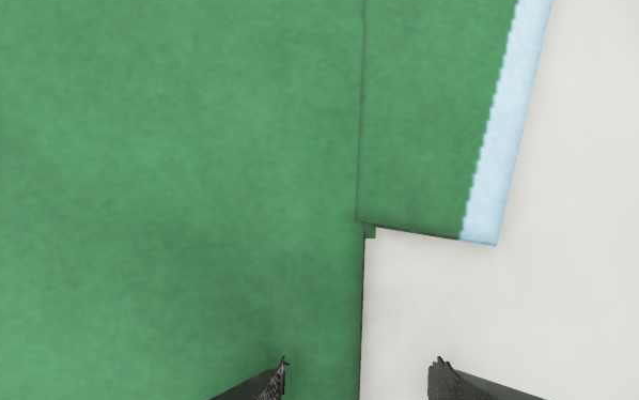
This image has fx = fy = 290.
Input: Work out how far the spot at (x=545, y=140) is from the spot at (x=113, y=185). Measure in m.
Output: The actual distance between the spot at (x=545, y=140) and the spot at (x=113, y=185) is close to 0.154 m.
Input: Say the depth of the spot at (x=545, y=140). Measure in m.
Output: The distance between the lens and the spot at (x=545, y=140) is 0.112 m.
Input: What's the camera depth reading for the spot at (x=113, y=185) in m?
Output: The z-distance from the camera to the spot at (x=113, y=185) is 0.091 m.
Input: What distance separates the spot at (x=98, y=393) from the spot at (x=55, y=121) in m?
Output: A straight line from the spot at (x=98, y=393) to the spot at (x=55, y=121) would be 0.085 m long.
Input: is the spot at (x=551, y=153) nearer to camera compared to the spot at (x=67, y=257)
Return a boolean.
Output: false
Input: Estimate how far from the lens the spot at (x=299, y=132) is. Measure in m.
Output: The range from the camera to the spot at (x=299, y=132) is 0.097 m.
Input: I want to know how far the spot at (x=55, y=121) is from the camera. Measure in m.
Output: From the viewpoint of this photo, the spot at (x=55, y=121) is 0.089 m away.
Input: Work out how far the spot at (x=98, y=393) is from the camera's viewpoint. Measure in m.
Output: Looking through the camera, the spot at (x=98, y=393) is about 0.089 m away.
